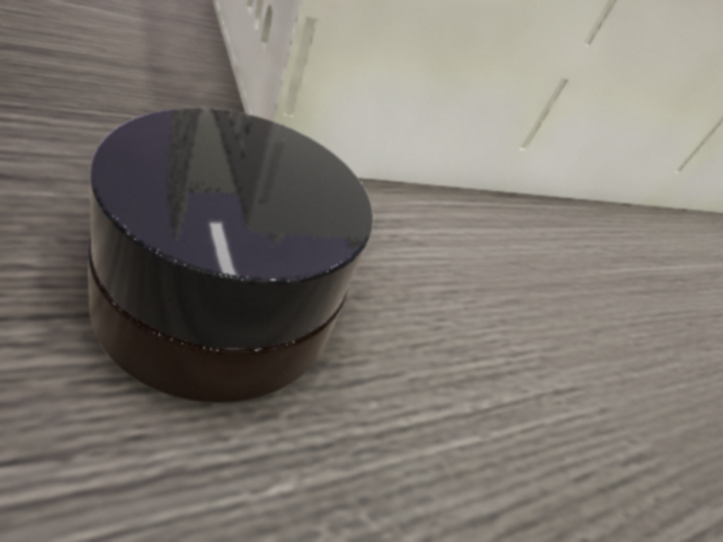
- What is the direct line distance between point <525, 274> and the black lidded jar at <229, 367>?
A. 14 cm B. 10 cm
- B
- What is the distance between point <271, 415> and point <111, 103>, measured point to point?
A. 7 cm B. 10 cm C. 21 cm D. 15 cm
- B
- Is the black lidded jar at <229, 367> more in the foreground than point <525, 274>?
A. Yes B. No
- A
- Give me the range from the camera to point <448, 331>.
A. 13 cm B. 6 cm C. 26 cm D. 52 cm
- A
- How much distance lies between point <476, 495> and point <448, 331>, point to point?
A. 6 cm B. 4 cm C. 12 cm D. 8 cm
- B
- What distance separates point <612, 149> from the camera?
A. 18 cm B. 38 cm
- A
